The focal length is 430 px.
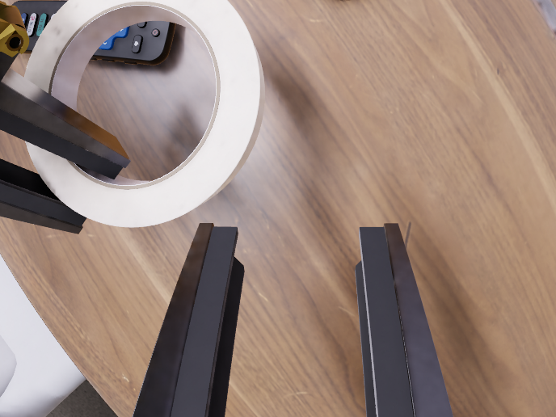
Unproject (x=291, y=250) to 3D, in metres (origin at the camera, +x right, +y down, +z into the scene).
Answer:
(0.009, 0.029, 0.291)

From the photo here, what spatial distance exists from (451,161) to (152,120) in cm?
20.8

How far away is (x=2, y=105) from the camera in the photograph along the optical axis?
0.129 metres

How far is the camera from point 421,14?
0.263m

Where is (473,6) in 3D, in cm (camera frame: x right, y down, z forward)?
(13.7, -14.5, 25.9)

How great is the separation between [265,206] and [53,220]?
14.5 cm

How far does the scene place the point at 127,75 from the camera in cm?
27.8

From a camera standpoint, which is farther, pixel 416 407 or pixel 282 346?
pixel 282 346

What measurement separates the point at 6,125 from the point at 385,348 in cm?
14.7

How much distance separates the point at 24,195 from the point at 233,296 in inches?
4.05

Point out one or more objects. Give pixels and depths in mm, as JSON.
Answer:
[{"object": "cream tape roll", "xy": [69, 37], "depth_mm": 167}]

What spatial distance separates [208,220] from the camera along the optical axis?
0.290 meters

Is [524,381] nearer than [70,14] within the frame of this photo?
No

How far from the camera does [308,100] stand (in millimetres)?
275

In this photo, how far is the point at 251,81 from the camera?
166 millimetres

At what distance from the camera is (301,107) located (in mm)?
276

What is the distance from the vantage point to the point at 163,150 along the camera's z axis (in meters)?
0.284

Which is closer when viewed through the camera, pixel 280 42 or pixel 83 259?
pixel 280 42
